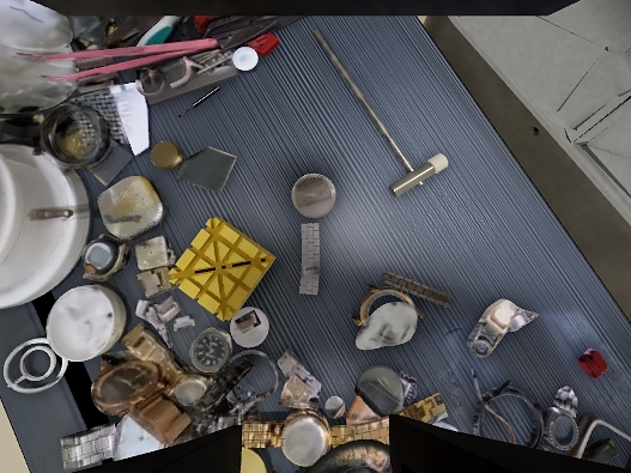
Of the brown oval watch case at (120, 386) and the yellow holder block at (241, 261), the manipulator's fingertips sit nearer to the yellow holder block.
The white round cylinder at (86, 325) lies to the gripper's left.
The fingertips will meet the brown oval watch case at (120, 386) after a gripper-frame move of 12.2 centimeters to the left, 2.1 centimeters down and 8.9 centimeters forward.
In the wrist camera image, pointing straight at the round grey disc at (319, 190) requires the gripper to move up.
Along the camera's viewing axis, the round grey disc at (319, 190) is 21.3 centimeters out.
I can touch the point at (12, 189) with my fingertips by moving 17.6 centimeters to the left, 9.6 centimeters up and 6.0 centimeters forward.
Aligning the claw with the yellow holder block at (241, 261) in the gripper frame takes 5.3 centimeters to the left and 5.4 centimeters up.
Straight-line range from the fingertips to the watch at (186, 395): 13.7 centimeters.
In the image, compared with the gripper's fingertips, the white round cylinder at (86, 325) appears higher.
